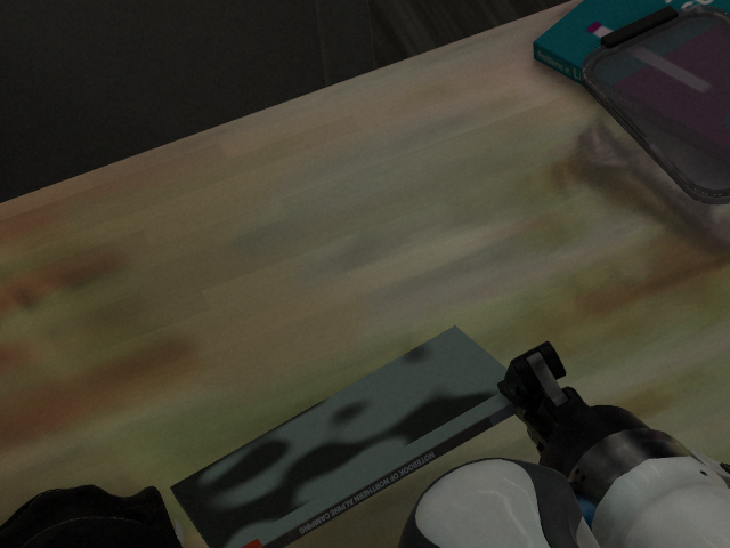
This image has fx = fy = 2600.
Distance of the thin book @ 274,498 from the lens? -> 1.67 m
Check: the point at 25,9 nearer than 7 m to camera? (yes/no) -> yes
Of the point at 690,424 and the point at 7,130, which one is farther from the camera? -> the point at 7,130
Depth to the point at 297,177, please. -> 2.09 m
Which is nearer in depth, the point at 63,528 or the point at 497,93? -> the point at 63,528
